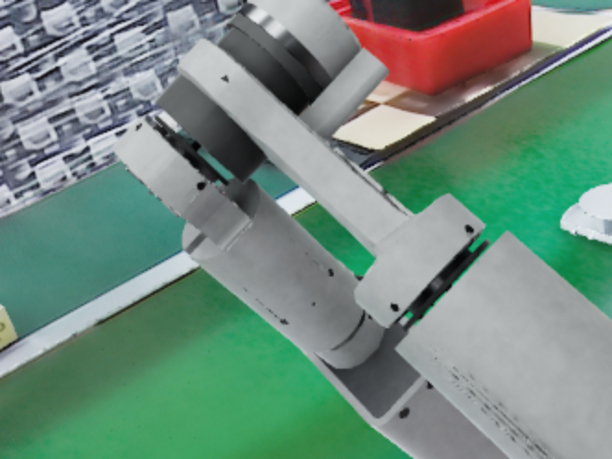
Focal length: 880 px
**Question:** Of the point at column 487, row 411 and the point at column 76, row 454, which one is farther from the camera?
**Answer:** the point at column 76, row 454

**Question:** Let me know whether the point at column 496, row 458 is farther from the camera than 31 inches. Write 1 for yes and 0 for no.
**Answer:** 0

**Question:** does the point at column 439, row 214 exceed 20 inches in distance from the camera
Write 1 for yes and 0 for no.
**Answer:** 0

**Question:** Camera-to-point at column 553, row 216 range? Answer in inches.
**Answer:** 36.2 inches

